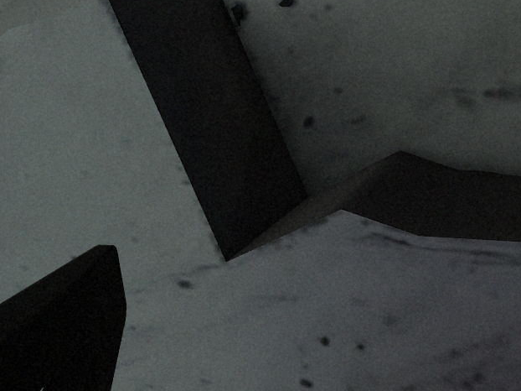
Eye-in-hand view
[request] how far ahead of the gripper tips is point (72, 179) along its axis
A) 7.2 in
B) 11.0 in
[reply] B
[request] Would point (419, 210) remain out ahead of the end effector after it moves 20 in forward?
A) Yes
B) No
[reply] B
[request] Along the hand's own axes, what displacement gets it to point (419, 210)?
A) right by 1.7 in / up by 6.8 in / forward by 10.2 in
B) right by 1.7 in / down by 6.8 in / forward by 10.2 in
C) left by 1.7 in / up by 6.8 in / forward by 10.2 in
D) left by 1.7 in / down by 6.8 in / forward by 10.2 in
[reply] B
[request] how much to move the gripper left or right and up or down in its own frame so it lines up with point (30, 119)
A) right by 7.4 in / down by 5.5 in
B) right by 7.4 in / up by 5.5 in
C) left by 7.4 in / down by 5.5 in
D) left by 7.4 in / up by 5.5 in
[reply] C
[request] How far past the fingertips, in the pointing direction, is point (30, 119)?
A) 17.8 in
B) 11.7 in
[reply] B
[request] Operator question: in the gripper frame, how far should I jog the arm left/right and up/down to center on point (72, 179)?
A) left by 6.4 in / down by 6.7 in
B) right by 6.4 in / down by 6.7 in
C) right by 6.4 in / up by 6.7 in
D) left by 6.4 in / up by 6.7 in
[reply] A
